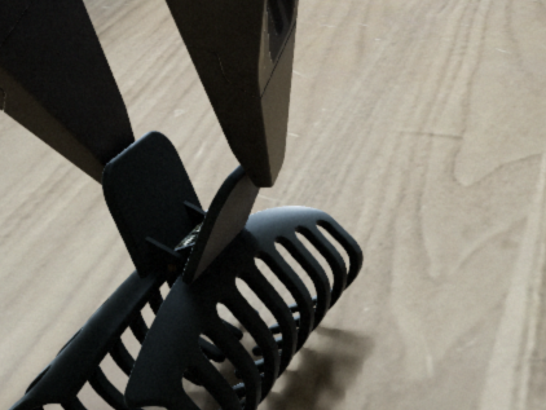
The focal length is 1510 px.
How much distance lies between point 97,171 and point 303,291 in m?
0.057

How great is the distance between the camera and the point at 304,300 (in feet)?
1.147

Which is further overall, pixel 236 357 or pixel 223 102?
pixel 236 357

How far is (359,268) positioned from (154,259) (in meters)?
0.074

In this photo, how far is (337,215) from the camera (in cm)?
46.4

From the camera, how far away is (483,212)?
0.463m

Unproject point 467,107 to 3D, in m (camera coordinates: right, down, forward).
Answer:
(0.071, -0.036, 0.555)

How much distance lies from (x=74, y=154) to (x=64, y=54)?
22 millimetres

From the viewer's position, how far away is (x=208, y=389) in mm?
307

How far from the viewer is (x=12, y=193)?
1.599 ft

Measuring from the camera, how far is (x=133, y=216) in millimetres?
326

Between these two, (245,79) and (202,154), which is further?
(202,154)

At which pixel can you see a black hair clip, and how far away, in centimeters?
(153, 201), 33.5 centimeters

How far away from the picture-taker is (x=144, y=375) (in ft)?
0.983

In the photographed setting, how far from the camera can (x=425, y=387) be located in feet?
1.193

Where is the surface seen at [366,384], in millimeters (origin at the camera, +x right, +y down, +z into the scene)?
(23, 44, 365)

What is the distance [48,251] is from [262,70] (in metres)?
0.173

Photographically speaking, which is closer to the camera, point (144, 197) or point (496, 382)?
point (144, 197)
